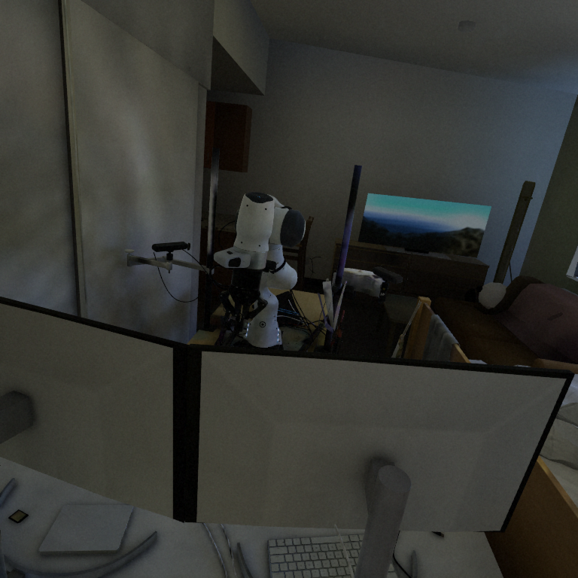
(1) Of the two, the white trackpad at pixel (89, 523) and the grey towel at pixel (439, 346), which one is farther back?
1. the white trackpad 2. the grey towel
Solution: 2
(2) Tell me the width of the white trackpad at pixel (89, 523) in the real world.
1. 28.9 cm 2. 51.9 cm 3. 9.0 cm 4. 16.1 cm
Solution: 4
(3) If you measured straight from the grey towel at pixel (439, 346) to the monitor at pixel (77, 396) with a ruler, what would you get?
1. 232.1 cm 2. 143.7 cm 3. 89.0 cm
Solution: 2
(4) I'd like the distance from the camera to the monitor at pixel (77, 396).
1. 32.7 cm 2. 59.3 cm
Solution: 2
